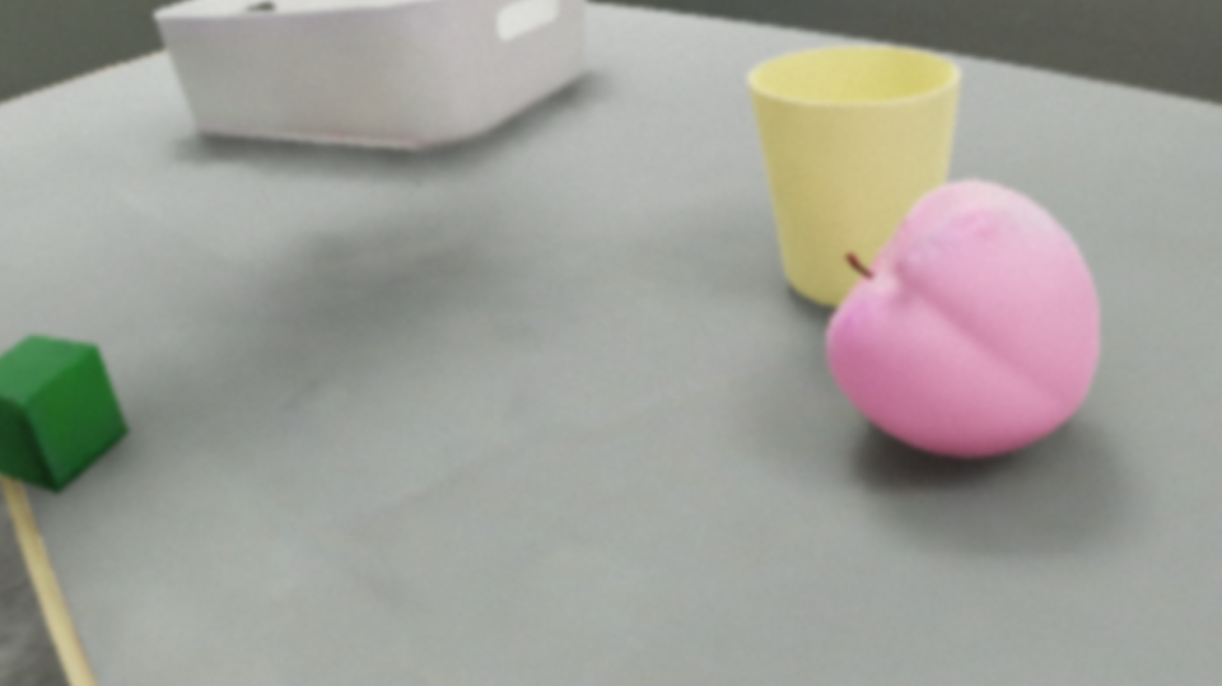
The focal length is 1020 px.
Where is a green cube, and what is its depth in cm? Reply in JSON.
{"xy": [26, 404], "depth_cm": 30.4}
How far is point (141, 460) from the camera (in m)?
0.333
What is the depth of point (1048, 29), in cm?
126.9
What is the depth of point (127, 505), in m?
0.309
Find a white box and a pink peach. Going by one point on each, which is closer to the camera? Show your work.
White box: pixel (330, 71), depth ≈ 60.6 cm
Pink peach: pixel (936, 323), depth ≈ 24.6 cm
Depths: 24.6 < 60.6
Closer: pink peach
